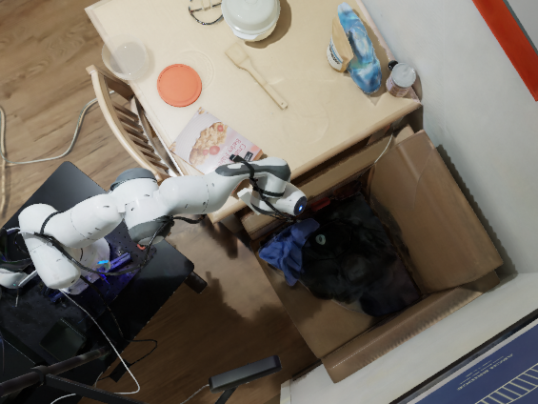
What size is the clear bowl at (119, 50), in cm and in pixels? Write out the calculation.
Physical span ≈ 15.3 cm
Opposite edges: (111, 71), (141, 41)
Apparent span = sqrt((141 - 111)^2 + (71 - 41)^2) = 42 px
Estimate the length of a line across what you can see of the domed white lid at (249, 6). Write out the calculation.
Physical span ≈ 20.2 cm
Opposite edges: (222, 6), (279, 6)
Apparent span = 279 - 222 = 57 px
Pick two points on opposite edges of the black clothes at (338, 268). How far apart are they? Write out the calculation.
Physical span ≈ 40.1 cm
Opposite edges: (305, 287), (390, 241)
Apparent span = sqrt((390 - 305)^2 + (287 - 241)^2) = 97 px
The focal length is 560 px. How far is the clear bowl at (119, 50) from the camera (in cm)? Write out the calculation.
Distance = focal length * physical span / apparent span = 560 * 15.3 / 42 = 204.0 cm
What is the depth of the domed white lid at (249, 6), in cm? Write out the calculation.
Distance = focal length * physical span / apparent span = 560 * 20.2 / 57 = 198.5 cm
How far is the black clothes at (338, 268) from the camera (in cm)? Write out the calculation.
Distance = focal length * physical span / apparent span = 560 * 40.1 / 97 = 231.5 cm
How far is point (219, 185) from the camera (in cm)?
158.1
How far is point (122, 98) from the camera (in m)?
2.77
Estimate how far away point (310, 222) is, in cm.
224.2
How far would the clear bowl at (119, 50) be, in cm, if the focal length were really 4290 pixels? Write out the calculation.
Distance = focal length * physical span / apparent span = 4290 * 15.3 / 42 = 1562.8 cm
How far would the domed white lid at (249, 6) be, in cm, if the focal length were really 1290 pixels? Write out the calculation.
Distance = focal length * physical span / apparent span = 1290 * 20.2 / 57 = 457.2 cm
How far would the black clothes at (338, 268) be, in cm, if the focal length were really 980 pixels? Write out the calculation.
Distance = focal length * physical span / apparent span = 980 * 40.1 / 97 = 405.1 cm
